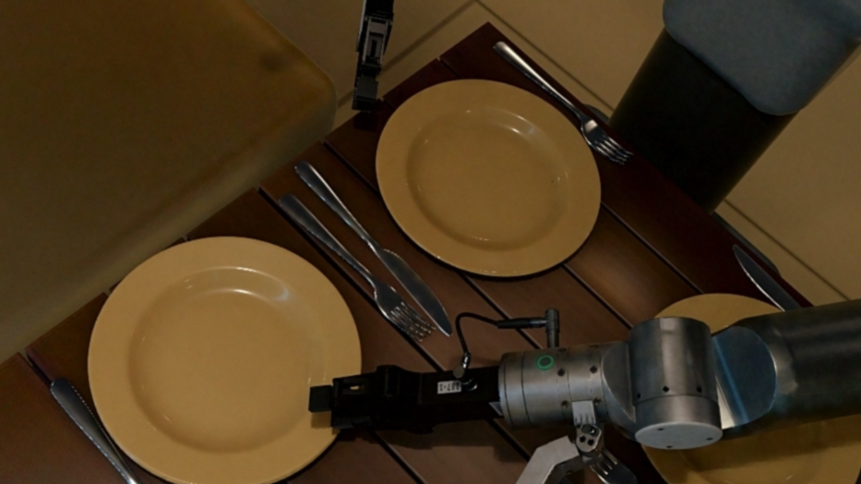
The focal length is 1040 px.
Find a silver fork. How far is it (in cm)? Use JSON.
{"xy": [619, 478], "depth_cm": 90.8}
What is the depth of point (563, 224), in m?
1.012
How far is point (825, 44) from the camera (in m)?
0.932
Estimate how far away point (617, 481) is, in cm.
90.7
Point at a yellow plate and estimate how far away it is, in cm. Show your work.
Location: (241, 366)
Endpoints: (178, 481), (266, 242)
Size in pixels = √((266 - 178)² + (481 - 242)²) = 255 px
Actual size ≈ 22.4 cm
Distance from the camera = focal length · actual size / size in pixels = 1040 · 22.4 / 255 = 91.4 cm
